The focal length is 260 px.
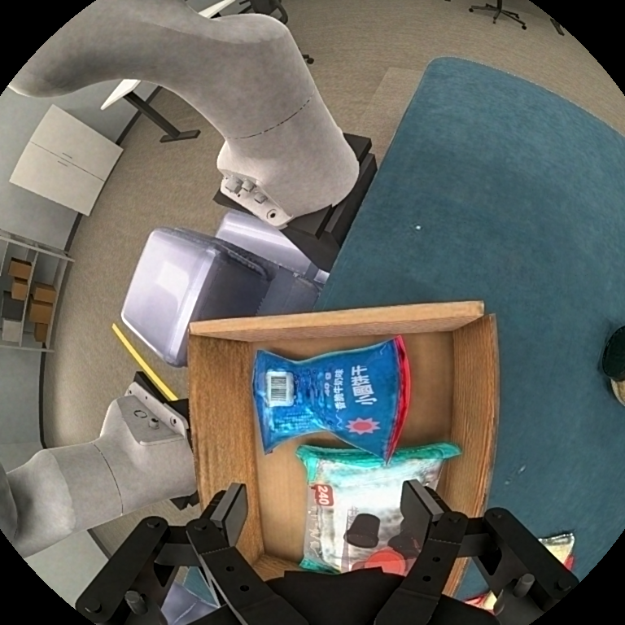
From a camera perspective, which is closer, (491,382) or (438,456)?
(491,382)

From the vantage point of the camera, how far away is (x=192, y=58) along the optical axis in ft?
0.333

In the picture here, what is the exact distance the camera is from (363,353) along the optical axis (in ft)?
0.770

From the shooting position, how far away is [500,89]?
0.258m

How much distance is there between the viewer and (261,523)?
0.289 m

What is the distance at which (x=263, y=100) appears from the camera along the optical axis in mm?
160

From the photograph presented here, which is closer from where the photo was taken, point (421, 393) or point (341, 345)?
point (421, 393)

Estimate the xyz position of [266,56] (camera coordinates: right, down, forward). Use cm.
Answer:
(-3.4, -18.8, 12.5)

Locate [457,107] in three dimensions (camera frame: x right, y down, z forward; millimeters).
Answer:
(234, -330, 283)

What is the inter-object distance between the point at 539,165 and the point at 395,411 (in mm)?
394

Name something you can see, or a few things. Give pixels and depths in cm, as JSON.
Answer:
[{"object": "blue snack bag", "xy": [345, 401], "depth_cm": 21.5}]

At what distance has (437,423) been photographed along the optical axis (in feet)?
0.804

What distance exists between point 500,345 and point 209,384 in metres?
0.318

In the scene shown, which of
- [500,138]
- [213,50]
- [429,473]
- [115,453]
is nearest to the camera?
[213,50]

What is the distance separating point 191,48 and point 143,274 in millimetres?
387

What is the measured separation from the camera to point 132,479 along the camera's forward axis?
0.226 metres

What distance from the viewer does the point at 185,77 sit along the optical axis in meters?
0.118

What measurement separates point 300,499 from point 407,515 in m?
0.236
